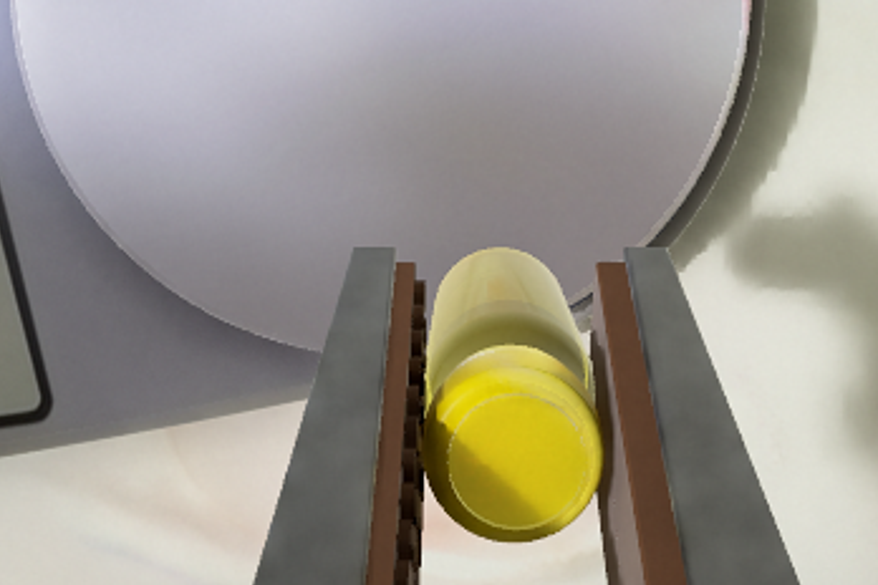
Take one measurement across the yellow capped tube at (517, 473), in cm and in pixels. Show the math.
True span ≈ 1.2 cm
Endpoints: (517, 393), (517, 529)
Span in pixels = 529 - 393 = 136 px
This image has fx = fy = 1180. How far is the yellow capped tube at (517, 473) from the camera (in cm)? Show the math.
Distance = focal length · true span / span in pixels = 1180 · 1.2 / 136 = 10.4 cm
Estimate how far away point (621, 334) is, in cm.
11.1
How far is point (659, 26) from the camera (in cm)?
22.8
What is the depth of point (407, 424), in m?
0.10
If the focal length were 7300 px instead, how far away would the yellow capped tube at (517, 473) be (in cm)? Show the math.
Distance = focal length · true span / span in pixels = 7300 · 1.2 / 136 = 64.4 cm
